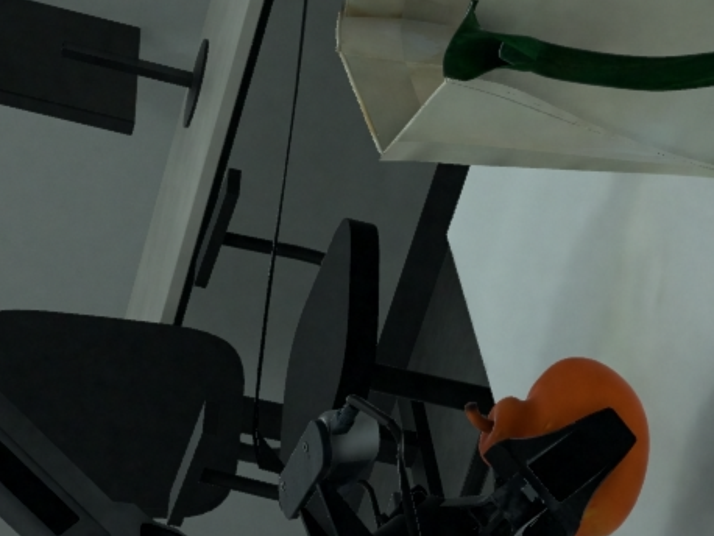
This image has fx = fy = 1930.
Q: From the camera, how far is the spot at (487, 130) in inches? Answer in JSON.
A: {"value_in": 33.6}
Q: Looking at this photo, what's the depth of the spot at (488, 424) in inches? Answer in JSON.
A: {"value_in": 36.9}
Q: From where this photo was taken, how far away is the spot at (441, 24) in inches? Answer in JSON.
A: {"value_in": 37.4}
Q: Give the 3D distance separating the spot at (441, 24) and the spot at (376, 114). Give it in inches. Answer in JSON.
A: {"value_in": 4.2}
